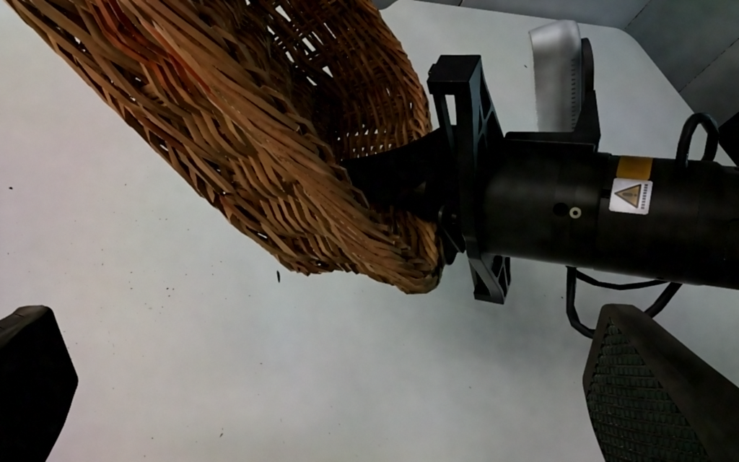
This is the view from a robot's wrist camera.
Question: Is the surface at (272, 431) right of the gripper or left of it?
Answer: left

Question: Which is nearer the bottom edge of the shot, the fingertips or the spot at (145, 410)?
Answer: the spot at (145, 410)

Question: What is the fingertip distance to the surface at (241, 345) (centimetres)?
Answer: 29.7 cm

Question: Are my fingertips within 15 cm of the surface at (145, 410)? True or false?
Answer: false

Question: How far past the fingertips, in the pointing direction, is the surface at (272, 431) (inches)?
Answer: 6.3 in

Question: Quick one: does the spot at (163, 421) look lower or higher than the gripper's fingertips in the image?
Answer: lower

